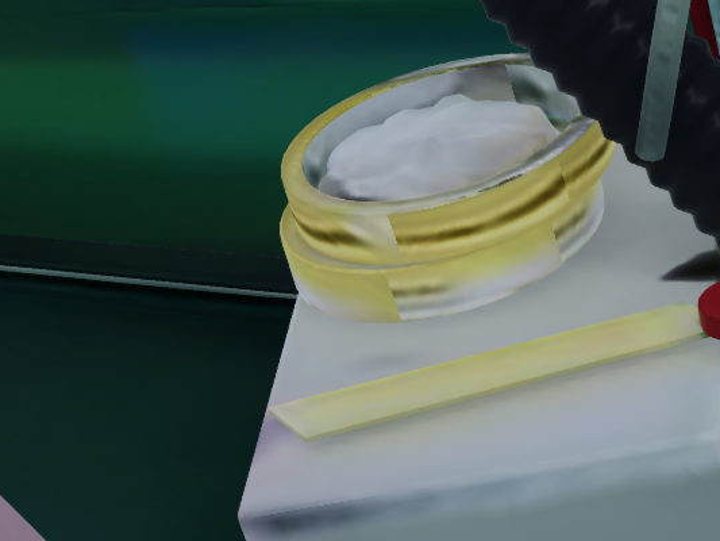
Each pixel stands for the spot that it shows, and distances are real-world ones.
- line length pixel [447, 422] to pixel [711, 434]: 7 cm
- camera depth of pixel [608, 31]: 43 cm
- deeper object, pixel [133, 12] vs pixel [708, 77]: pixel [133, 12]
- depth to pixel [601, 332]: 45 cm
